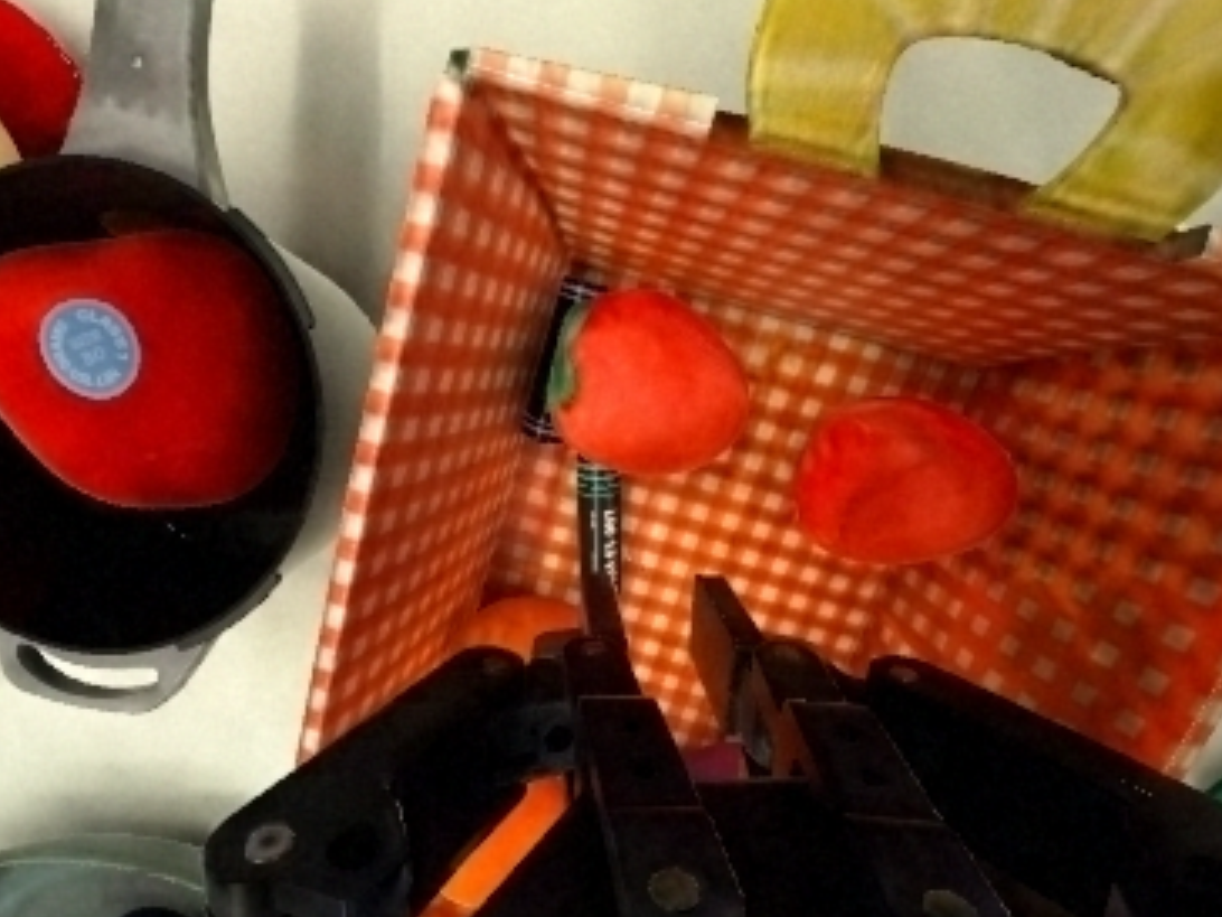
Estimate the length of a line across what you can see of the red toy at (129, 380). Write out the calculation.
Real span ≈ 7.8 cm
Edge pixels: (129, 211), (129, 506)
Apparent span = 506 - 211 = 295 px
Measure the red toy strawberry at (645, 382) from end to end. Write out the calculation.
Real span ≈ 5.0 cm
Edge pixels: (551, 382), (747, 382)
Apparent span = 747 - 551 = 196 px
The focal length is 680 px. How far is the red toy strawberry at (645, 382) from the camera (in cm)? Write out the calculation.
Distance from the camera = focal length × real span / apparent span = 680 × 5.0 / 196 = 17.3 cm
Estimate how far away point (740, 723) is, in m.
0.132
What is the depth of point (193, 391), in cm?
17.3
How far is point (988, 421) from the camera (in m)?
0.195
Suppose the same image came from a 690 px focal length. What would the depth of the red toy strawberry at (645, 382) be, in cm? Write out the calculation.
Distance from the camera = focal length × real span / apparent span = 690 × 5.0 / 196 = 17.6 cm
